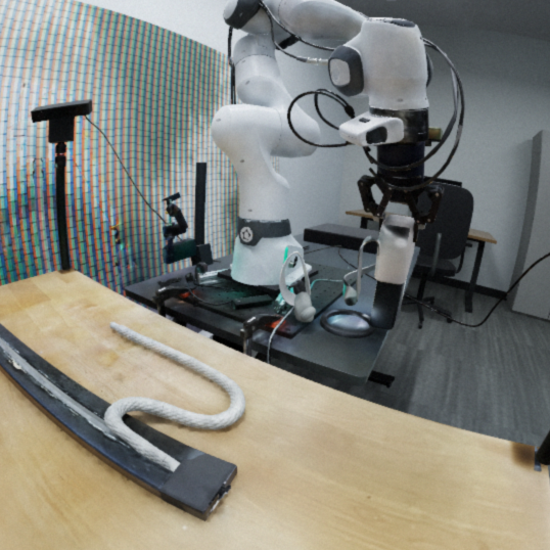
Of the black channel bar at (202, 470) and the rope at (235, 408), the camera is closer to the black channel bar.
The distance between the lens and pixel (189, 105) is 57.2 inches.
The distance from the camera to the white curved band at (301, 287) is 22.9 inches.
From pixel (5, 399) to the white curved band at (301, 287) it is 21.0 inches.
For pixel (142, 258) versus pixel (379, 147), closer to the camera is pixel (379, 147).
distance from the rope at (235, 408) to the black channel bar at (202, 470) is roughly 4.0 inches
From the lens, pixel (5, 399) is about 11.7 inches away.
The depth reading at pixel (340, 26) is 18.1 inches.
